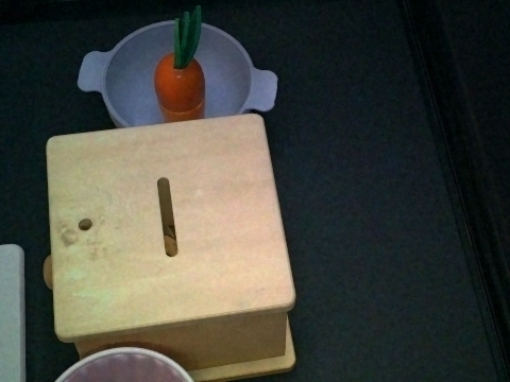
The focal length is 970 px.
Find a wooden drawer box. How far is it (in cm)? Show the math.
Location: (218, 192)
Edge pixels: (43, 269), (285, 241)
Span in pixels = √((285 − 43)² + (269 − 241)²) = 244 px
Real span ≈ 16.9 cm
Distance = focal length × real span / span in pixels = 970 × 16.9 / 244 = 67.2 cm
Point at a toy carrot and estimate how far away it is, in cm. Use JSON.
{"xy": [182, 66], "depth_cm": 72.2}
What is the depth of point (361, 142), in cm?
80.3
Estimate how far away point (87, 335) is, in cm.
58.9
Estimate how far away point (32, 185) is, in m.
0.765
